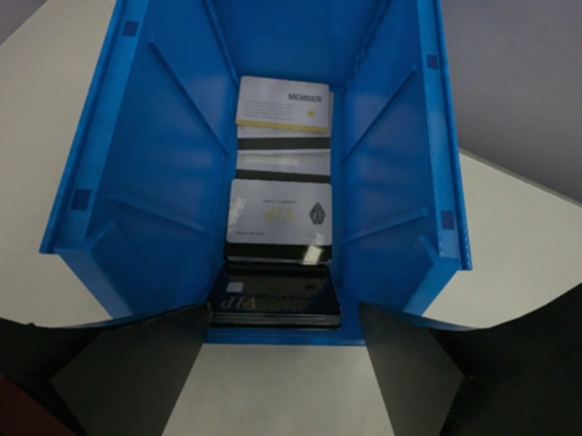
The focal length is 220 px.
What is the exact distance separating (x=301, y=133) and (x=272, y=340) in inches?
6.76

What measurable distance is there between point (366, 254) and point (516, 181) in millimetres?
200

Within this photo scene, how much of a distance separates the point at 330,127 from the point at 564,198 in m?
0.300

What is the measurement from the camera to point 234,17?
0.178m

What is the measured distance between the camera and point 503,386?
4.2 centimetres

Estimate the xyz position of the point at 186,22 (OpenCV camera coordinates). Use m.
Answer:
(-0.061, -0.117, 0.138)

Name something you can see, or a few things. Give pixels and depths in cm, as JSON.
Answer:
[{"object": "black card", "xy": [262, 278], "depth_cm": 16.7}]

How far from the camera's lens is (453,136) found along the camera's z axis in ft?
0.308

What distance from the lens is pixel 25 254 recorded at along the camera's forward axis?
189mm

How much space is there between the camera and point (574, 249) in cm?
20.2

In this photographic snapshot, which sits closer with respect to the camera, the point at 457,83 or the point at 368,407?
the point at 368,407

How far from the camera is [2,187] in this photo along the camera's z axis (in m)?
0.201

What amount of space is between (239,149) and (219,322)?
0.468 ft

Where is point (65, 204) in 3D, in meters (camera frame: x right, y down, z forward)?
(-0.080, -0.005, 0.085)

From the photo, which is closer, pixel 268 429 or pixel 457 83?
pixel 268 429

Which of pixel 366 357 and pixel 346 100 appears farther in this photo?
pixel 346 100

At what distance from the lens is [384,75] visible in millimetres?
143

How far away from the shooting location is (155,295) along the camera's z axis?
0.399 feet
